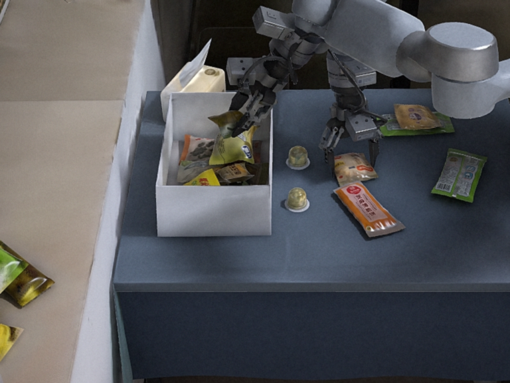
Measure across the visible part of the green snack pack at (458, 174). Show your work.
Actual span ≈ 7.2 cm
Edges: (442, 169), (478, 181)
Span in pixels = sqrt((478 - 442)^2 + (181 - 169)^2) = 38 px
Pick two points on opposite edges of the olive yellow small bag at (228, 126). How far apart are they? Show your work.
Actual span ≈ 4.6 cm
Edges: (224, 112), (231, 136)
Span in pixels = sqrt((231 - 224)^2 + (136 - 112)^2) = 25 px
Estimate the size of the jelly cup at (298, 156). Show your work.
Actual span ≈ 4.7 cm
Edges: (298, 146), (298, 169)
Span in pixels = 169 - 146 = 23 px
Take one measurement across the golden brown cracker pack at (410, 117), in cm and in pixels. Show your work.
Actual span ≈ 8.9 cm
Edges: (396, 117), (436, 117)
Span in pixels = 436 - 396 = 40 px
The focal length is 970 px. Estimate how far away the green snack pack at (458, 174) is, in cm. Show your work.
Distance = focal length * actual span / span in pixels = 970 * 7.2 / 38 = 183.8 cm
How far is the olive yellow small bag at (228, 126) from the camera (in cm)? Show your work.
Distance = focal length * actual span / span in pixels = 970 * 4.6 / 25 = 178.5 cm
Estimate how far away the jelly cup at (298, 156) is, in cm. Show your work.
Distance = focal length * actual span / span in pixels = 970 * 4.7 / 23 = 198.2 cm
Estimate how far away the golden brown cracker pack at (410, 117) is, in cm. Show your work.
Distance = focal length * actual span / span in pixels = 970 * 8.9 / 40 = 215.8 cm
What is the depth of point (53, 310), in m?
1.50
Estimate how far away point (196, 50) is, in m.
3.22
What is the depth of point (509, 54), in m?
3.31
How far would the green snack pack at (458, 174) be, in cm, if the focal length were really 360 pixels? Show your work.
Distance = focal length * actual span / span in pixels = 360 * 7.2 / 38 = 68.2 cm
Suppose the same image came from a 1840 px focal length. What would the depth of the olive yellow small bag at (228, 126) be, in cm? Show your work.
Distance = focal length * actual span / span in pixels = 1840 * 4.6 / 25 = 338.6 cm
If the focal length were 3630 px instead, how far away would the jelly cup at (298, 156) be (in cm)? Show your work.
Distance = focal length * actual span / span in pixels = 3630 * 4.7 / 23 = 741.8 cm
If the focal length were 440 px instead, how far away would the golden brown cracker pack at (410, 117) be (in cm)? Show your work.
Distance = focal length * actual span / span in pixels = 440 * 8.9 / 40 = 97.9 cm
